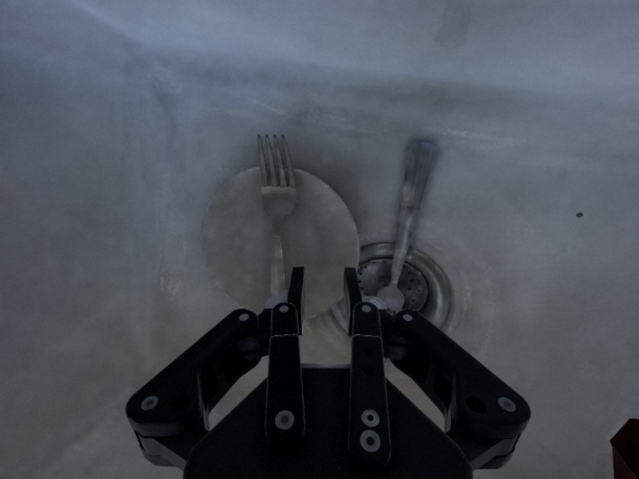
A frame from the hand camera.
1. Is the silver fork @ column 273, row 201 in excess of 20 centimeters from the lens? (yes/no)
Yes.
2. Is the utensil @ column 418, row 161 in excess of 50 centimeters from the lens? (yes/no)
No.
3. Is pixel column 184, row 375 in excess of 5 centimeters from the lens? (yes/no)
Yes.
4. Is pixel column 190, row 478 in excess of 20 centimeters from the lens? (yes/no)
No.
5. Is pixel column 594, row 298 in excess of 40 centimeters from the lens? (yes/no)
No.
6. Is pixel column 352, row 259 in excess of 39 centimeters from the lens? (yes/no)
No.
